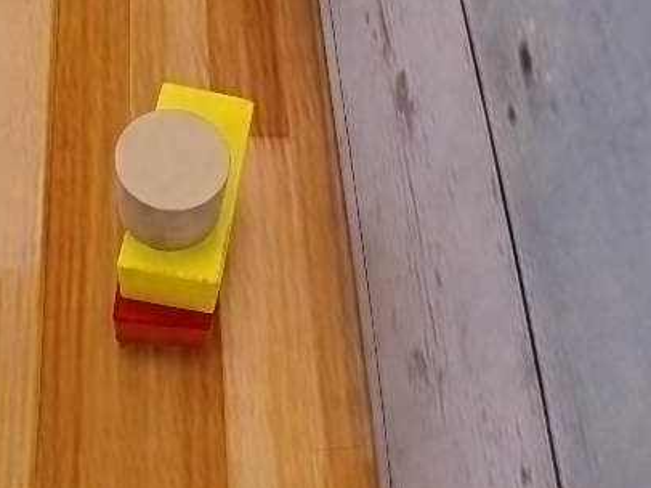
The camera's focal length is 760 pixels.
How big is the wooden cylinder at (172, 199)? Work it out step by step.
Actual span ≈ 3.9 cm
Edge pixels: (172, 109), (172, 251)
Span in pixels = 251 - 109 = 142 px
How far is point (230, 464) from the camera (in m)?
0.246
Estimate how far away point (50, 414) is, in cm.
24.1
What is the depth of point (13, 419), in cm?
23.9
